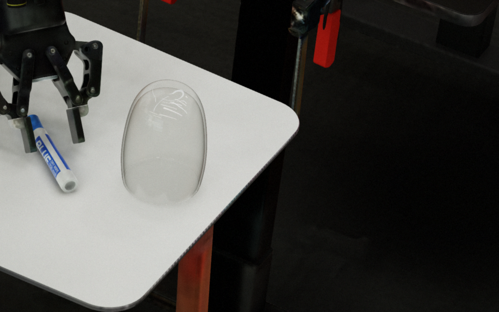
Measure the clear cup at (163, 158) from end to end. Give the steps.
True size ≈ 13.0 cm
Opposite edges: (163, 79), (163, 205)
Size in the image = 205 - 79 = 126 px
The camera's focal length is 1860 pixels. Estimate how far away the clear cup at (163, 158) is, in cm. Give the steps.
Distance = focal length × true size / size in the image = 1860 × 13.0 / 126 = 191.9 cm
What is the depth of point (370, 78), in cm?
322.7
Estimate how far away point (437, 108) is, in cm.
317.5
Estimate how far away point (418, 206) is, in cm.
295.8
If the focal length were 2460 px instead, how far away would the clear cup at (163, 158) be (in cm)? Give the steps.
Distance = focal length × true size / size in the image = 2460 × 13.0 / 126 = 253.8 cm
